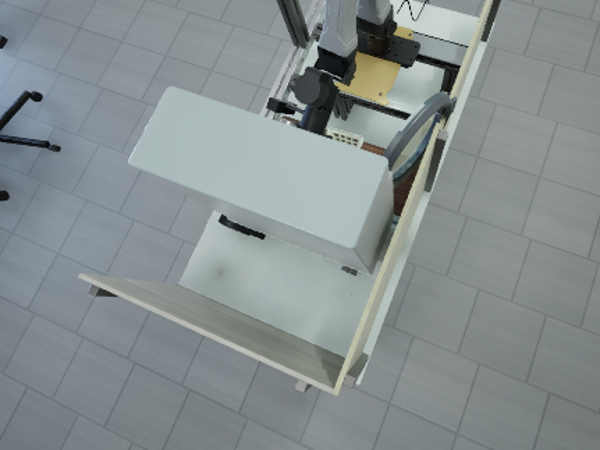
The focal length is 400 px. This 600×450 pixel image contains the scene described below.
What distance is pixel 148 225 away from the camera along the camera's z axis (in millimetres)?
2170

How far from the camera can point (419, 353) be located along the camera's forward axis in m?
1.722

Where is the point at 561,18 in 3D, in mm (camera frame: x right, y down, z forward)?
(1367, -1081, 1876)

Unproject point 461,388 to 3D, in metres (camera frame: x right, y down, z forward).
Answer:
(0.702, 0.708, 1.652)

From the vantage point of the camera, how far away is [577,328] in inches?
62.33

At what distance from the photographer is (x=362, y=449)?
5.585 ft

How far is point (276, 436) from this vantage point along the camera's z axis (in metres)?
1.801

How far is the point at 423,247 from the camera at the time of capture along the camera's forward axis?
181.1cm

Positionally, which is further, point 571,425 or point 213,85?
point 213,85

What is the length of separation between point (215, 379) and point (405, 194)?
1372mm

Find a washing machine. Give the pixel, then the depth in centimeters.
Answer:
[304,212], 56.4 centimeters

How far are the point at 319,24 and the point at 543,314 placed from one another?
1494 mm

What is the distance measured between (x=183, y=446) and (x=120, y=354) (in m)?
0.526

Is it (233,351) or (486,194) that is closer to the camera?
(486,194)

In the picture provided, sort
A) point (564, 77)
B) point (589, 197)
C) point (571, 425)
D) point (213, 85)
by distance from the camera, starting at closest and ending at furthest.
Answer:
point (571, 425) → point (589, 197) → point (564, 77) → point (213, 85)

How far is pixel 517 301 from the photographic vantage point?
1664 mm

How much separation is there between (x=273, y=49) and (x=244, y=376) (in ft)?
5.616

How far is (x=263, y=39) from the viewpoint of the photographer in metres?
2.255
